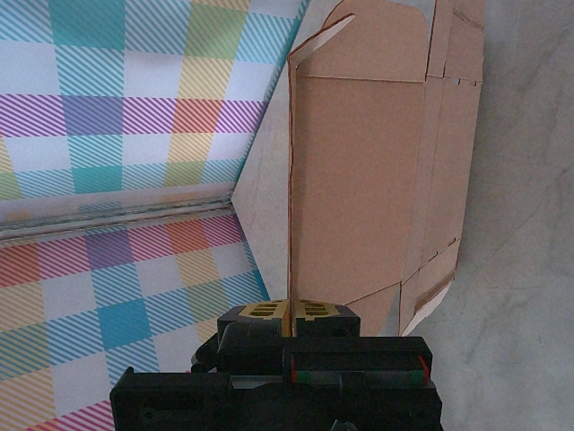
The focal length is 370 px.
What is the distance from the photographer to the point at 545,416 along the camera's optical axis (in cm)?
34.1

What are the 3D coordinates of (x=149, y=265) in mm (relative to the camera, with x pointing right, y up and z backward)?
(-314, -114, -848)

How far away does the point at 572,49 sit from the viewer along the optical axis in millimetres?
282

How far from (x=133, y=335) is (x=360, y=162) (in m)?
0.70

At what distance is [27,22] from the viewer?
47.7 cm

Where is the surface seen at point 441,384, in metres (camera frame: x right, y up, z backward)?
(0.191, -0.209, -0.444)

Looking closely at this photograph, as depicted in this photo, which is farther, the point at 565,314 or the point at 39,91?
the point at 39,91

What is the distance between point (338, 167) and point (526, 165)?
22.6 cm

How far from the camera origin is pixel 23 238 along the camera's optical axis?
2.544 ft

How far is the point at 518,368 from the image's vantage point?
357 millimetres

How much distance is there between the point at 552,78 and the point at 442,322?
27.8 centimetres

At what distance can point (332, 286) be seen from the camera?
0.23 m

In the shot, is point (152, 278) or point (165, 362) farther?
point (152, 278)

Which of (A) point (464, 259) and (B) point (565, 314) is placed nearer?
(B) point (565, 314)

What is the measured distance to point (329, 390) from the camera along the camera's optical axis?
4.36 inches

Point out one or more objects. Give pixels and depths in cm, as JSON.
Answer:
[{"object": "unfolded pinkish-brown cardboard box", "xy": [351, 227], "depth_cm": 22.1}]

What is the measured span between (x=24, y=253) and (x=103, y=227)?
0.15 m

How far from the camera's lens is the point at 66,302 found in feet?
2.45
